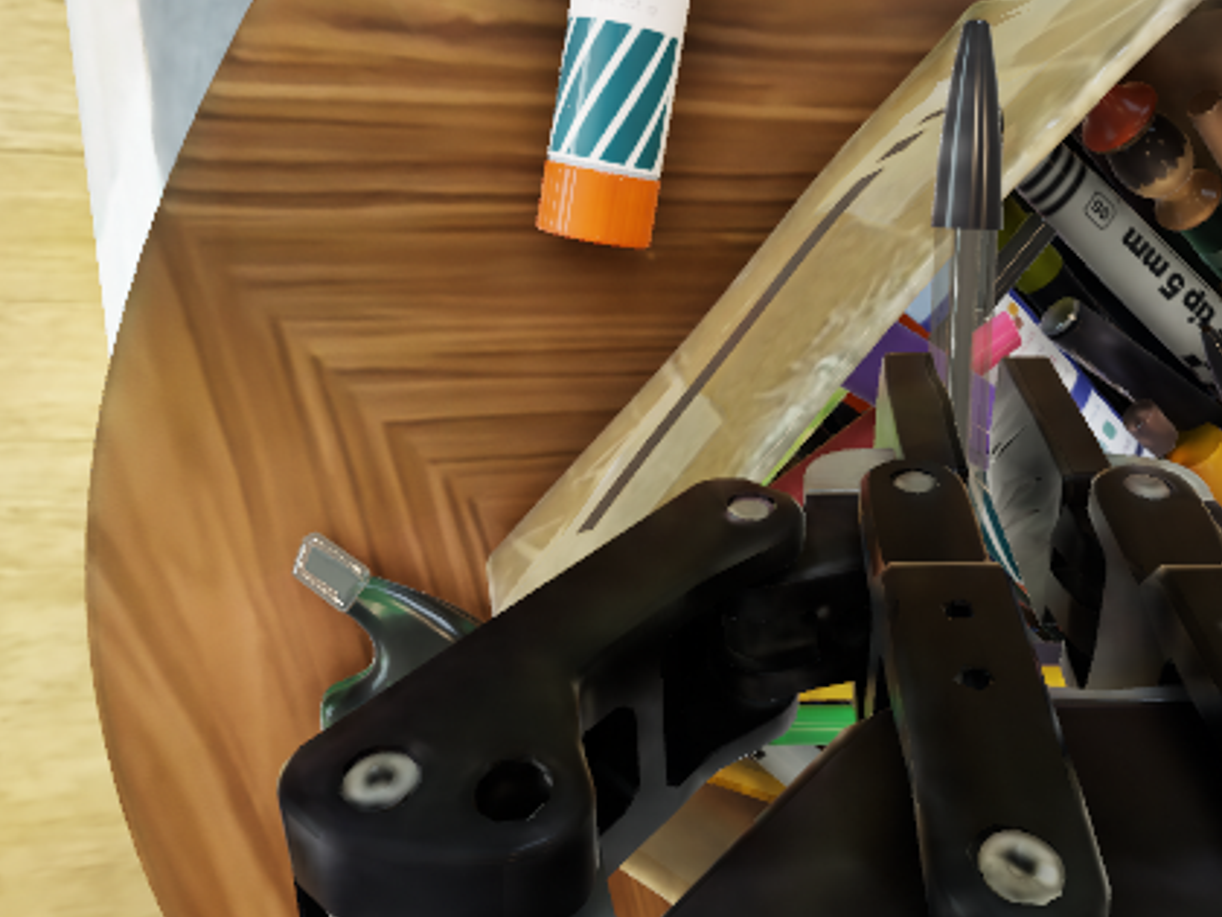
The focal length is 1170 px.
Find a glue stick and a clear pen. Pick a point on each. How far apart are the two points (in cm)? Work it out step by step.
Glue stick: pixel (624, 88), depth ≈ 26.2 cm
Clear pen: pixel (961, 330), depth ≈ 16.5 cm
Offset in the image plane ≈ 8.6 cm
Depth offset = 26.2 - 16.5 = 9.7 cm
Straight-line distance = √(offset in the image plane² + depth offset²) = √(8.6² + 9.7²) = 13.0 cm
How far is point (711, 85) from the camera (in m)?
0.294
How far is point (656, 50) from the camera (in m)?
0.264
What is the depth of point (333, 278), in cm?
28.2
